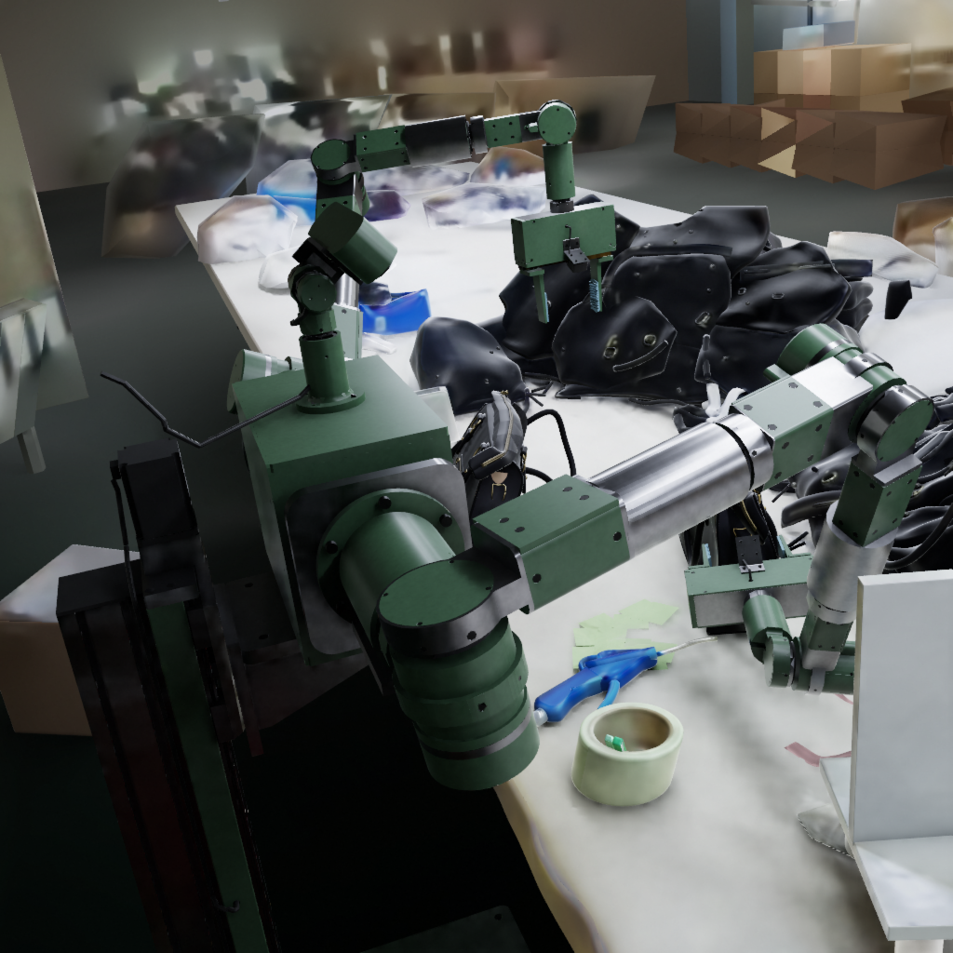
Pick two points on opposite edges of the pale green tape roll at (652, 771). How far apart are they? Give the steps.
Actual size ~ 11.7 cm
Edge pixels: (616, 805), (637, 702)
Size in pixels = sqrt((637 - 616)**2 + (805 - 702)**2) = 105 px
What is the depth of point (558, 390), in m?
2.333
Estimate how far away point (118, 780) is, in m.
1.065
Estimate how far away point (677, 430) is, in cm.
208.2
